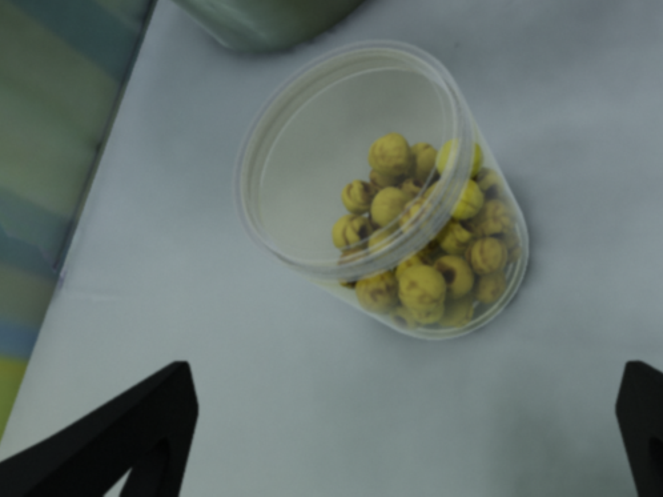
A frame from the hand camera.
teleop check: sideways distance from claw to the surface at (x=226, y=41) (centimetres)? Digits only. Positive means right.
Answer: -14
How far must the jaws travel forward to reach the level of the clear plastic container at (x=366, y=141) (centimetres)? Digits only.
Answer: 11
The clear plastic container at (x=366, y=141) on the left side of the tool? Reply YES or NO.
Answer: YES
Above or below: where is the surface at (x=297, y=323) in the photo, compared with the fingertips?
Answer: above
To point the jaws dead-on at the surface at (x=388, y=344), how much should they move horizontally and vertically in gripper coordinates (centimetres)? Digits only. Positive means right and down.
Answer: (-1, 11)
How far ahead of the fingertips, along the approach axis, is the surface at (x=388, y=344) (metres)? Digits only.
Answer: 0.15
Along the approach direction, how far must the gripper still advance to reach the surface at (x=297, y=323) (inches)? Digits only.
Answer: 7
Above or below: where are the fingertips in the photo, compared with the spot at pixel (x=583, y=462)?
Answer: above
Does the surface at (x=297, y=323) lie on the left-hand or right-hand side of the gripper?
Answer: left
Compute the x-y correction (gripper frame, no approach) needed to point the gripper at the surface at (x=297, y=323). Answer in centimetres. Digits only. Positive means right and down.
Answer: (-6, 12)
